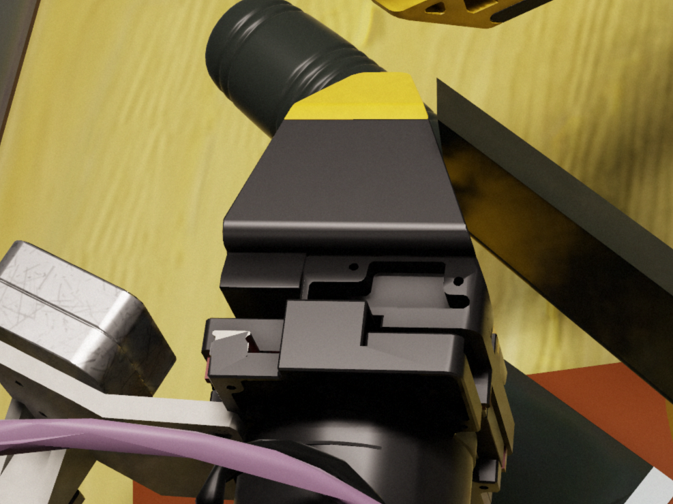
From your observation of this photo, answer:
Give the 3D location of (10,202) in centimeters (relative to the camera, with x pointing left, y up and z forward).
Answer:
(13.8, 2.1, 88.2)

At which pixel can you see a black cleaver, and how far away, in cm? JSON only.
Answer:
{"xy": [591, 252], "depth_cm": 47.1}

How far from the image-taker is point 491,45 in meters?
0.887

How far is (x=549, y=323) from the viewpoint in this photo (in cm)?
82.1

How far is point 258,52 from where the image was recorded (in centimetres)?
55.2

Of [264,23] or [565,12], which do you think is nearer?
[264,23]

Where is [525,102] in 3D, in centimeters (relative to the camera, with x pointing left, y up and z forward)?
(-7.9, 6.3, 87.1)

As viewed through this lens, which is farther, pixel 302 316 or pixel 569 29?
pixel 569 29

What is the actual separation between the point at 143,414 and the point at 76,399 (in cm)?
1.7

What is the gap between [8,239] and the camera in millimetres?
874

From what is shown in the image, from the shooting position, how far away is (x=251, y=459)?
423mm

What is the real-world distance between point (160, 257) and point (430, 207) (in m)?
0.384

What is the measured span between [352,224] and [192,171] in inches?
15.53

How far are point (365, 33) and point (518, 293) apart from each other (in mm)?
144

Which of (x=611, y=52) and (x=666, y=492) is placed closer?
(x=666, y=492)

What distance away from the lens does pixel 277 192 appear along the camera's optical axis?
1.632 feet

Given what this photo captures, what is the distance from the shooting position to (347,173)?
49.6cm

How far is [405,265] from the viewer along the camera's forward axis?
0.491 m
